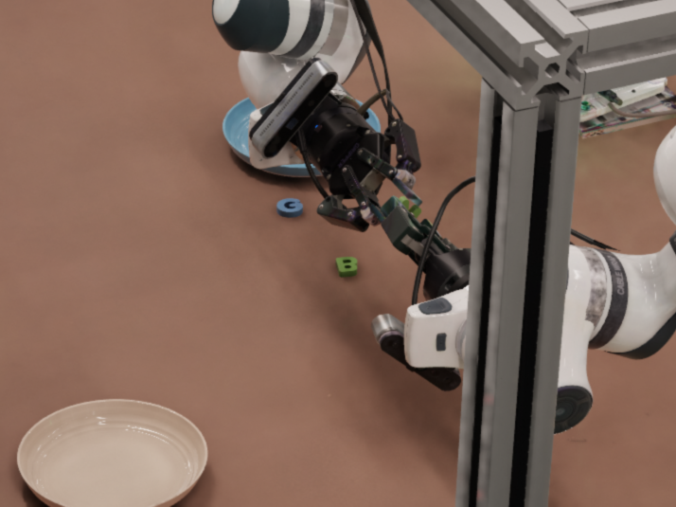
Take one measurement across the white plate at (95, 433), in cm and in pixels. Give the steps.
True span ≈ 19.8 cm
Edge pixels: (18, 452), (207, 452)
Apparent span = 207 - 18 = 189 px
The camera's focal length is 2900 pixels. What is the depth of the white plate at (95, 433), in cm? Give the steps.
Distance = focal length * true span / apparent span = 2900 * 19.8 / 189 = 303.8 cm
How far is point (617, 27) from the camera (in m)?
1.490
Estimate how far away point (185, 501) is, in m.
3.024
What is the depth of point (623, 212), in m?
3.546
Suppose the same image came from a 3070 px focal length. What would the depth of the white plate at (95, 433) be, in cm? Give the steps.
Distance = focal length * true span / apparent span = 3070 * 19.8 / 189 = 321.6 cm
